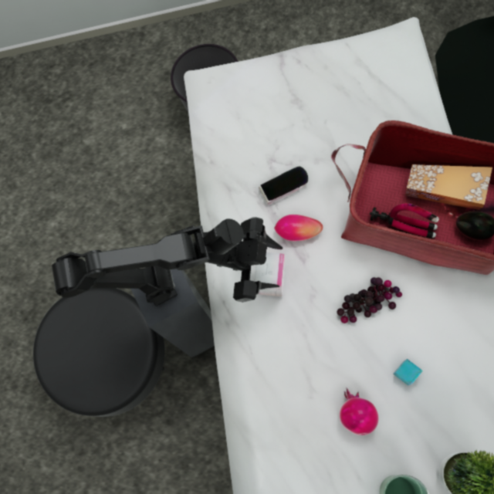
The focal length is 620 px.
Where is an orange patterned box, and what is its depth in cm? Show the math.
Position in the image: (439, 177)
Opposite edges: (444, 203), (451, 165)
Size in the image = sqrt((451 - 444)^2 + (203 - 165)^2) = 39 px
True size ≈ 9.3 cm
Depth = focal length * true size / size in the image = 620 * 9.3 / 39 = 147.8 cm
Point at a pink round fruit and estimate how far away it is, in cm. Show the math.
Position in the image: (359, 422)
Opposite edges: (341, 407), (378, 419)
Size in the image = sqrt((378 - 341)^2 + (419 - 407)^2) = 39 px
True size ≈ 8.1 cm
Depth = focal length * true size / size in the image = 620 * 8.1 / 39 = 128.8 cm
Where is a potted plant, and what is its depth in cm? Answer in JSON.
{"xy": [461, 476], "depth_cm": 117.4}
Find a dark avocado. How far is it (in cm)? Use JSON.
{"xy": [483, 229], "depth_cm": 141.2}
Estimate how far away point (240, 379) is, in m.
1.497
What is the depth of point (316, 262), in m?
1.537
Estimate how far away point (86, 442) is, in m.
2.250
